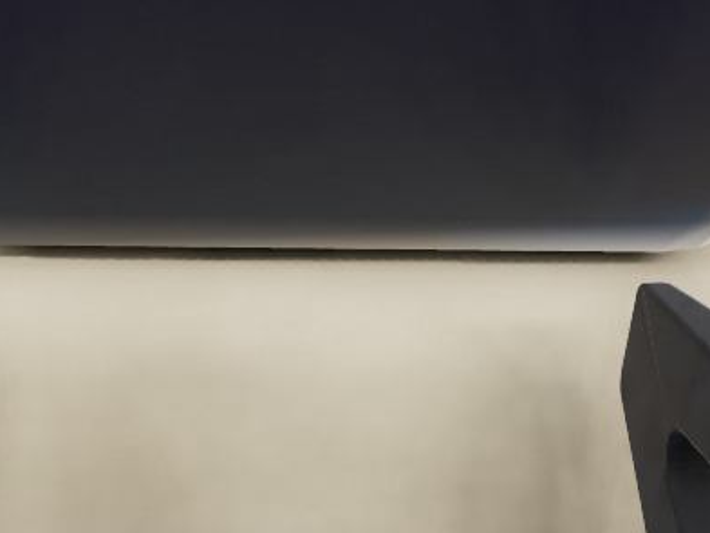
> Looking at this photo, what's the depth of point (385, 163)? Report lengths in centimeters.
It's 11.6cm away.
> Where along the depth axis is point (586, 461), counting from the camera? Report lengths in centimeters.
That's 13.2cm.
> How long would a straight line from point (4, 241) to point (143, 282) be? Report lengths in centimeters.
About 1.6cm, straight-line.
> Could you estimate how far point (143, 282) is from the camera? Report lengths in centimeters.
Maybe 13.5cm.
